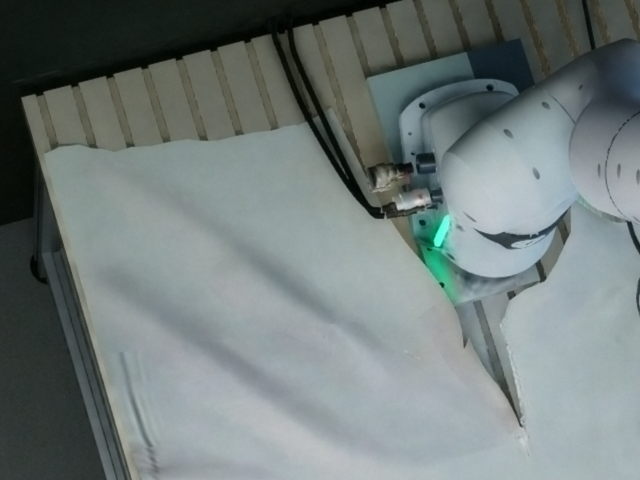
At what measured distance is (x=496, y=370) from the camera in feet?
8.638

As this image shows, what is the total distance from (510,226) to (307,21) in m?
0.569

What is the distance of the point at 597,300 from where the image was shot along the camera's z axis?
8.662 feet

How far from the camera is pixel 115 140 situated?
8.612 ft

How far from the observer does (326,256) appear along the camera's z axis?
262.4 cm

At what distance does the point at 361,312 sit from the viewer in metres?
2.614

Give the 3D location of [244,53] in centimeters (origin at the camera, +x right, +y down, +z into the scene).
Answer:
(-8.5, -20.9, 266.5)

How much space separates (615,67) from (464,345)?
480 mm

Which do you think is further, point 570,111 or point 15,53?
point 15,53

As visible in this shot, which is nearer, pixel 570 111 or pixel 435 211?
pixel 570 111

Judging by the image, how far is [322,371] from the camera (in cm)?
259.4

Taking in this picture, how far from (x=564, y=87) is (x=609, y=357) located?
1.558ft

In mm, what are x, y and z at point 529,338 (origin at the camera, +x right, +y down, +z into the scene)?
(232, 109, 2627)

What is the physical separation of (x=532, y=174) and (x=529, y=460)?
1.559ft

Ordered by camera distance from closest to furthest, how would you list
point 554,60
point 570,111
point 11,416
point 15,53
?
1. point 570,111
2. point 15,53
3. point 554,60
4. point 11,416

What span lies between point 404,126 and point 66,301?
715 millimetres

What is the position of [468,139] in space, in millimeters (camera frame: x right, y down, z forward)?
(141, -96, 2258)

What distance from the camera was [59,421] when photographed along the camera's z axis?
3300 millimetres

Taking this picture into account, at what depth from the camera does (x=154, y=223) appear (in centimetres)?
260.5

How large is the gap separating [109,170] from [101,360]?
0.210 meters

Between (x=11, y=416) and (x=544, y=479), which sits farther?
(x=11, y=416)

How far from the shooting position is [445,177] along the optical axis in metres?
2.265

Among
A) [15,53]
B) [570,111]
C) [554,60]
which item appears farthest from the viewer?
[554,60]
